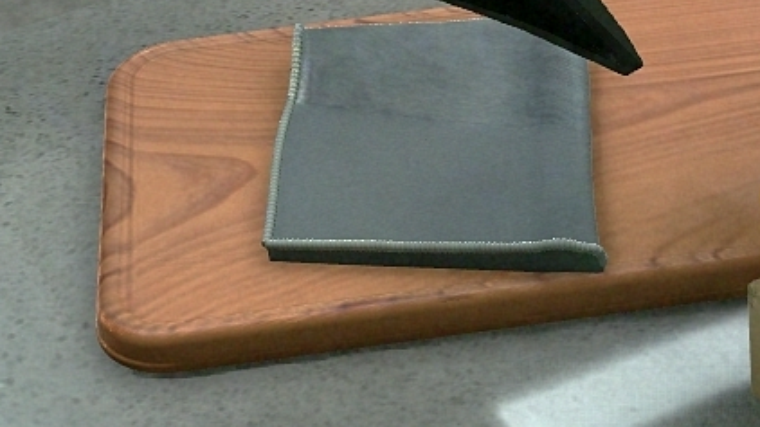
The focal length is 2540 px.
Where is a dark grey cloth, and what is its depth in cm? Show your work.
Pixel: (434, 80)
Opposite edges: (275, 136), (592, 148)
Size in pixels = sqrt((592 - 275)**2 + (148 - 136)**2) = 317 px
Real size ~ 13.6 cm
Depth = focal length * real size / size in pixels = 2540 * 13.6 / 317 = 109.0 cm
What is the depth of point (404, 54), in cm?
110.2
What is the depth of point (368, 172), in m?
1.039
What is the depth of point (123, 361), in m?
0.985
